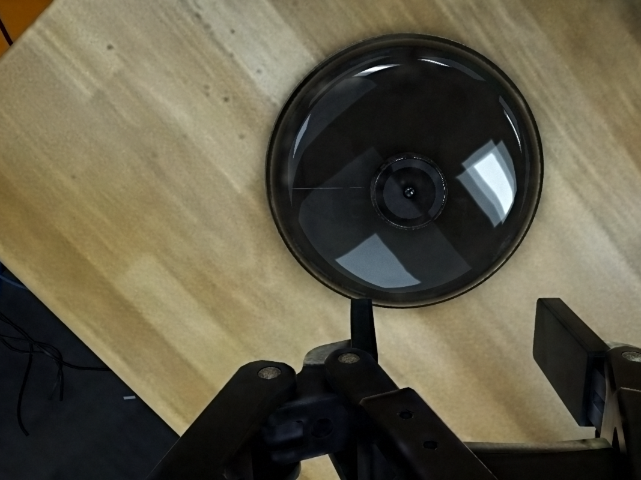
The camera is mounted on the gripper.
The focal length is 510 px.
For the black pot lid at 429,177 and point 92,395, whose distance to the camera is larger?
point 92,395
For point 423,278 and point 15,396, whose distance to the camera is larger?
point 15,396
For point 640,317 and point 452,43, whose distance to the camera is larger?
point 640,317
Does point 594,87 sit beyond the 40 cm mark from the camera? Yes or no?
no
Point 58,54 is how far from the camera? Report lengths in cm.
22.8 cm
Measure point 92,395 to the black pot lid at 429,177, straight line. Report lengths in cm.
118.6 cm
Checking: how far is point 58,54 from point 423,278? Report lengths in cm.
18.9 cm
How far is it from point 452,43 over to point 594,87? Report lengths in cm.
6.5 cm
